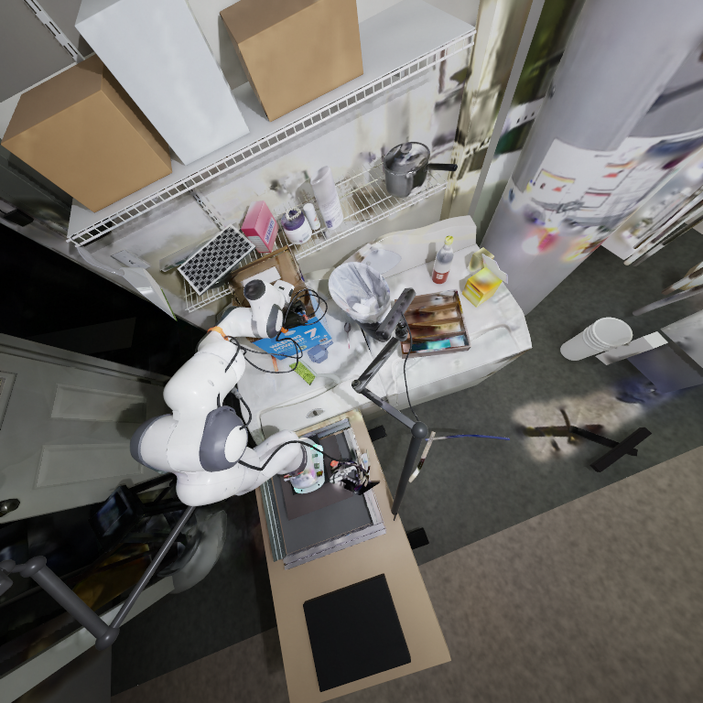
the yellow package at x=481, y=285 range from camera:
96.0 centimetres
range to the spot at pixel x=83, y=122:
50.9 centimetres
the spot at pixel x=312, y=303 camera distance:
94.8 centimetres
range to the spot at pixel x=411, y=93:
92.4 centimetres
